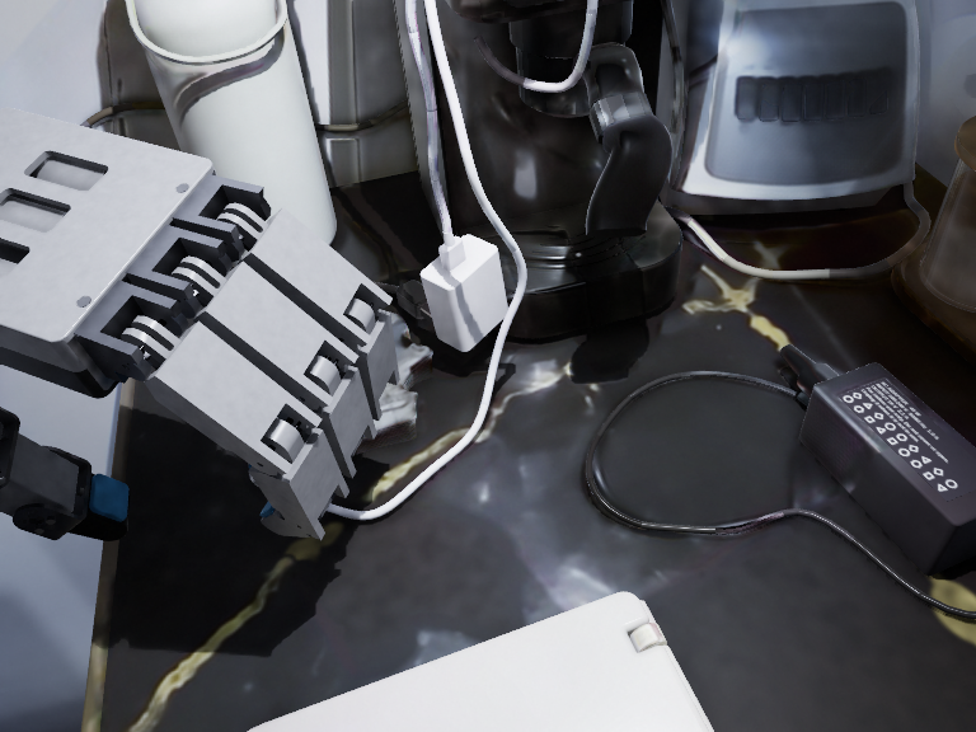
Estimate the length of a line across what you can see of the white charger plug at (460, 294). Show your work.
True size ≈ 4.8 cm
Opposite edges: (428, 303), (503, 283)
Size in the image = √((503 − 428)² + (303 − 283)²) = 78 px
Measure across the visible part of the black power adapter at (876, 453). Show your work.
True size ≈ 6.0 cm
Opposite edges: (841, 486), (927, 406)
Size in the image = √((927 − 841)² + (486 − 406)²) = 117 px
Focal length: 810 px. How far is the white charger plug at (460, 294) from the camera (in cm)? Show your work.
Depth = focal length × true size / size in the image = 810 × 4.8 / 78 = 49.8 cm
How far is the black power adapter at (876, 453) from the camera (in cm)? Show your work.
Depth = focal length × true size / size in the image = 810 × 6.0 / 117 = 41.5 cm
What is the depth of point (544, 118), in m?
0.520
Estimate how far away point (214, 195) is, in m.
0.323
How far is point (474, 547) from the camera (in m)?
0.425
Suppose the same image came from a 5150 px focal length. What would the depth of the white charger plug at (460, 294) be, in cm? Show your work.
Depth = focal length × true size / size in the image = 5150 × 4.8 / 78 = 316.9 cm
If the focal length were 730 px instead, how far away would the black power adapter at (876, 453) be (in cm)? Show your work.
Depth = focal length × true size / size in the image = 730 × 6.0 / 117 = 37.4 cm
